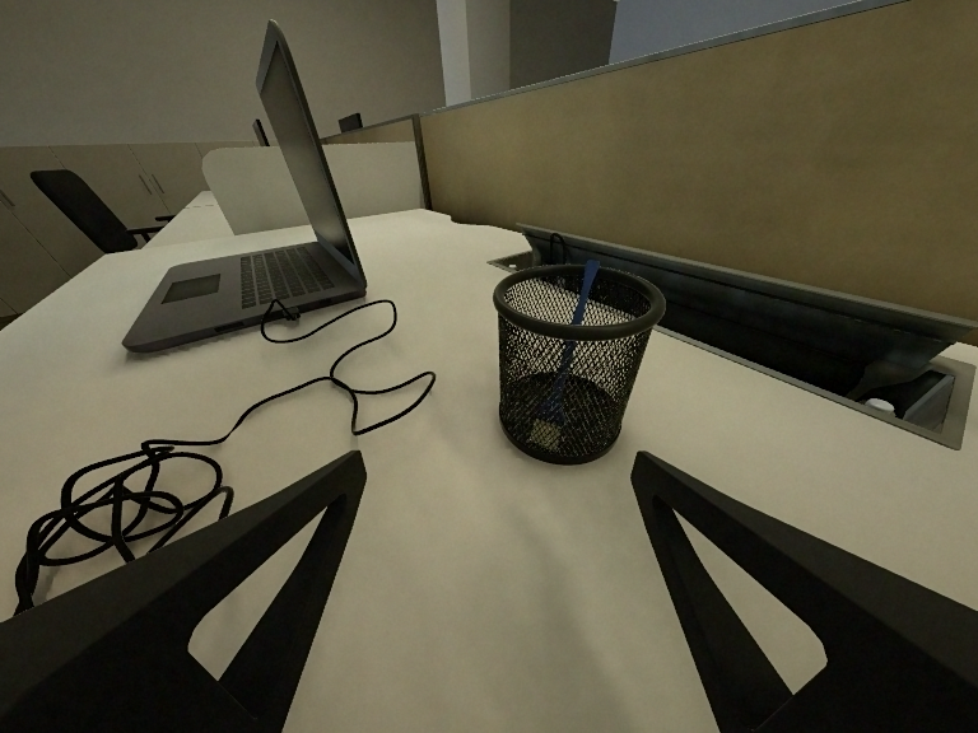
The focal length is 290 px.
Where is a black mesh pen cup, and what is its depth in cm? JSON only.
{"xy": [611, 424], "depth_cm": 16.9}
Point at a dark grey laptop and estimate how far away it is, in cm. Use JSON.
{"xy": [238, 294], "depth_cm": 39.3}
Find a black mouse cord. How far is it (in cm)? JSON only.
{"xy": [27, 582], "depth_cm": 13.0}
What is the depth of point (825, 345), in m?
0.271
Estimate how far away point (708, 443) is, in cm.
19.0
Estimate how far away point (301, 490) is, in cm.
7.7
